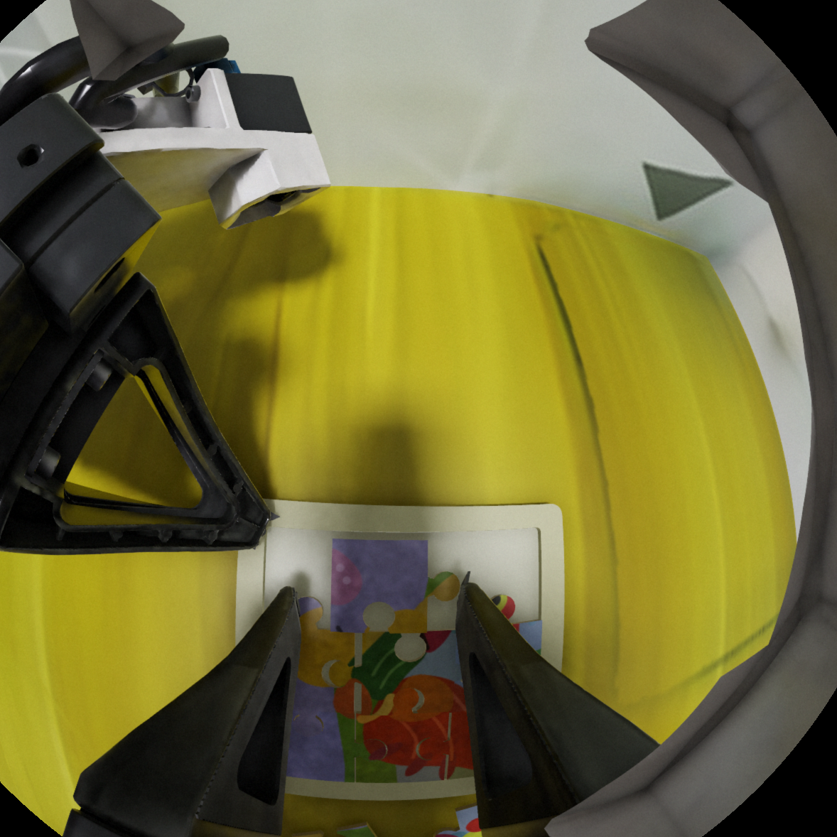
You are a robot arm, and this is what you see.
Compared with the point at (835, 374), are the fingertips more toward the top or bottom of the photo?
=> bottom
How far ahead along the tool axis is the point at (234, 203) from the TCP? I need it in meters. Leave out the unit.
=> 0.040
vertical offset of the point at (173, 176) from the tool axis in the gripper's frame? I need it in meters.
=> up 0.113
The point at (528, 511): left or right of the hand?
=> right
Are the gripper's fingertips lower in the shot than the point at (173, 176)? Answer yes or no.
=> yes
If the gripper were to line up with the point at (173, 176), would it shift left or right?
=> left
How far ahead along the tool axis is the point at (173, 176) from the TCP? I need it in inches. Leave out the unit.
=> 1.0
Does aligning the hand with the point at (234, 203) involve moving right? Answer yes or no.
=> no
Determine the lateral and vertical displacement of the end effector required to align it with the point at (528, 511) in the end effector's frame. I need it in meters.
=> right 0.050, up 0.011
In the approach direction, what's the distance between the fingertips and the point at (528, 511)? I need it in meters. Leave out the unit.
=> 0.025
